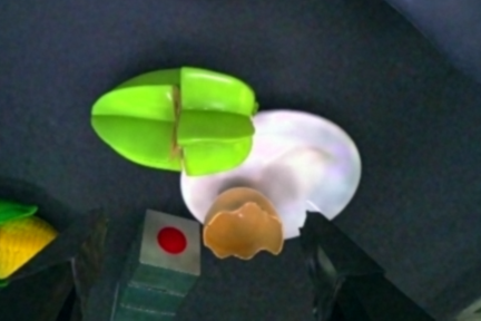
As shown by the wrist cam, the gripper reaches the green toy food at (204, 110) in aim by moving up.
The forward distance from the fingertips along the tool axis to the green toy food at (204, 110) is 43 millimeters.
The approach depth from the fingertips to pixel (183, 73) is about 47 millimeters.
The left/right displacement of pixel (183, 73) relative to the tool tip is 7 millimeters left.
